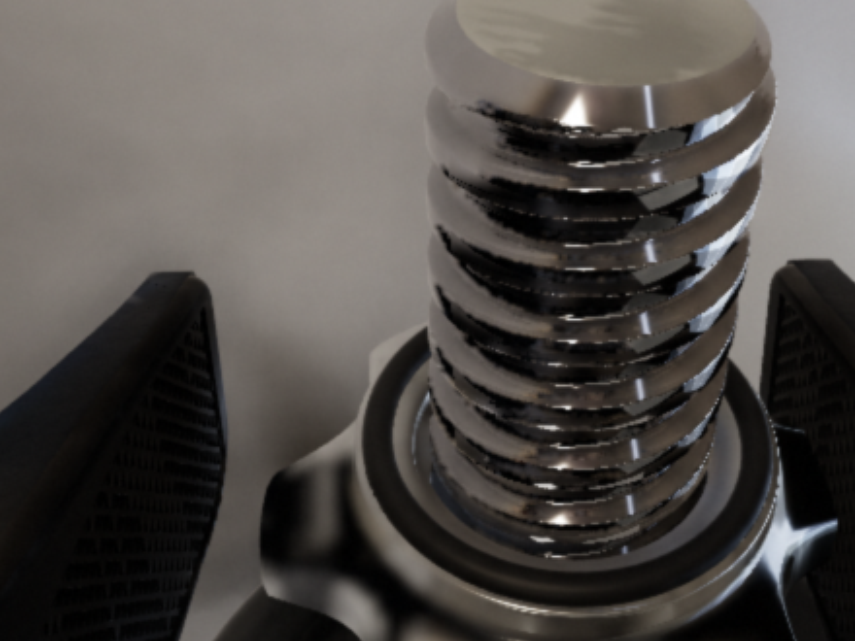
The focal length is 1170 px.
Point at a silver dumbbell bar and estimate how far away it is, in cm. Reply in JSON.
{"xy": [630, 267], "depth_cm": 7.6}
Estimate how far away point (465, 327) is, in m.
0.08
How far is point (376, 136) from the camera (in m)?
0.13
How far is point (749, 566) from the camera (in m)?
0.09
